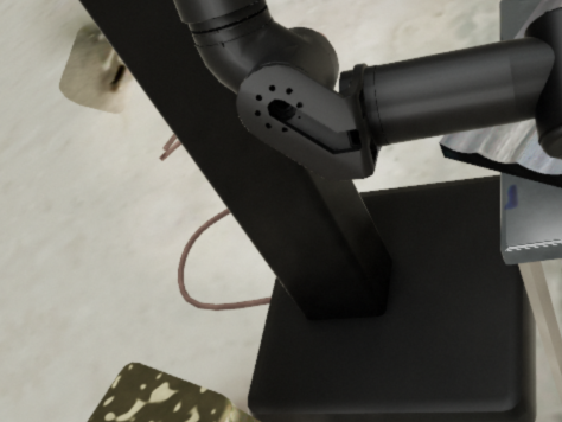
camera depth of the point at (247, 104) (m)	0.7
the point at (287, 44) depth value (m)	0.7
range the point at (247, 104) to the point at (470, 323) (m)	0.9
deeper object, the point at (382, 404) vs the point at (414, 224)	point at (414, 224)
